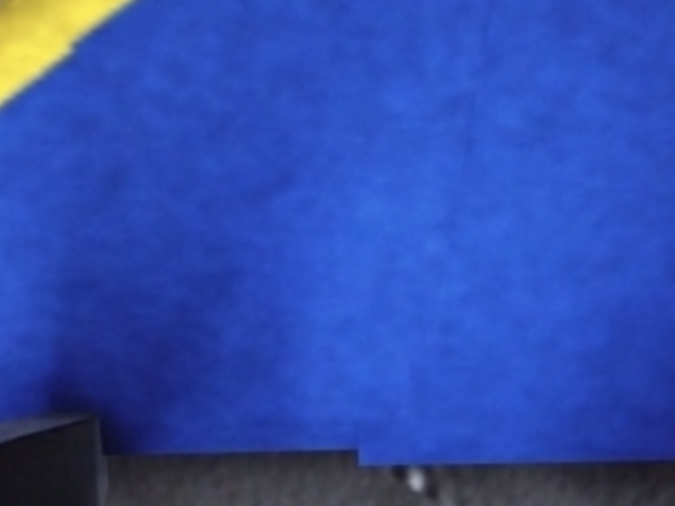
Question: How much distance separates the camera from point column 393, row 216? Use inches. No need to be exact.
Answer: ~6 inches.

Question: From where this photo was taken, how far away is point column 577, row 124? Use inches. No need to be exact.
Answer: ~6 inches.

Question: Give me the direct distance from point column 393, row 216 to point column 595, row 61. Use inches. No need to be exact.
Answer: ~1 inch.

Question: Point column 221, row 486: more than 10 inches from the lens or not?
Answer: No.

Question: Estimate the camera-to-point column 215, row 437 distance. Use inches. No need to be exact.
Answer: ~6 inches.

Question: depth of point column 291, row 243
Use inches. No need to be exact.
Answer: ~6 inches.

